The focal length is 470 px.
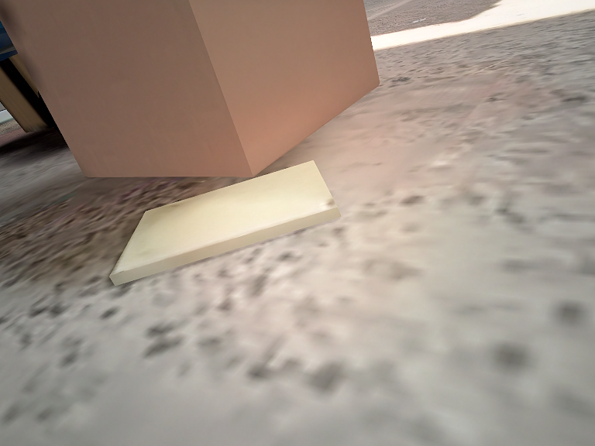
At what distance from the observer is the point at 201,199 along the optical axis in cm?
29.2

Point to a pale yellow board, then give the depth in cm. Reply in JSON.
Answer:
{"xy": [304, 198], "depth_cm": 24.7}

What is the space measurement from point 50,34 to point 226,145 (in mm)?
178

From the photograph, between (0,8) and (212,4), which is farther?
(0,8)

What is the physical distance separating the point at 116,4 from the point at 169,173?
0.403ft

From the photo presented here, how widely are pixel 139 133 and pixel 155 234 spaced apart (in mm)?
137

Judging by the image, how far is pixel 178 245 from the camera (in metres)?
0.239

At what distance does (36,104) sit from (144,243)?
82.8cm

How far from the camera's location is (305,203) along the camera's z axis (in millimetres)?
241

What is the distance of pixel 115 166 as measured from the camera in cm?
41.6

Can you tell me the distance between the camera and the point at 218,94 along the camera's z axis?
0.294 metres

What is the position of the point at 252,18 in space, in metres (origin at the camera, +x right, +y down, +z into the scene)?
(-0.030, -0.134, 0.311)

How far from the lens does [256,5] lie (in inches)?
12.34

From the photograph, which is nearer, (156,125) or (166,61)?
(166,61)

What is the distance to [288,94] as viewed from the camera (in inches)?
13.53

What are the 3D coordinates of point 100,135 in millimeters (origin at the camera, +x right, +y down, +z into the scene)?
(-167, -75, 402)

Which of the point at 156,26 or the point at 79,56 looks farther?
the point at 79,56

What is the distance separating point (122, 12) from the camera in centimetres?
30.5
